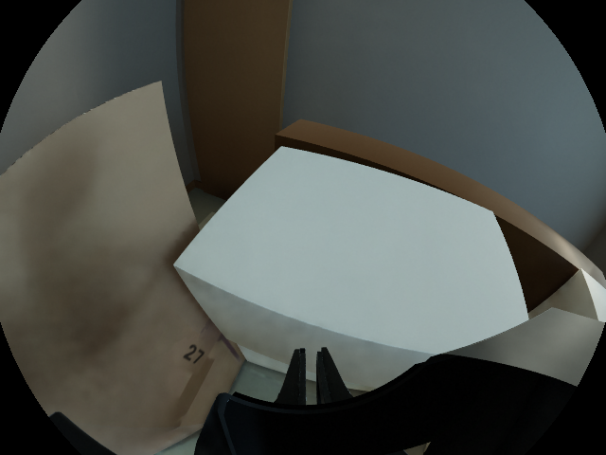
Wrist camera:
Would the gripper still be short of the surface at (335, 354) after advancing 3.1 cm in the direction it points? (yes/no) Yes
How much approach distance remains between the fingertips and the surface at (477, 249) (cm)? About 10.0 cm
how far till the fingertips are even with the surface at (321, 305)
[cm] About 4.2 cm
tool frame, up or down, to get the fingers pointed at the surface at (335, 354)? Down
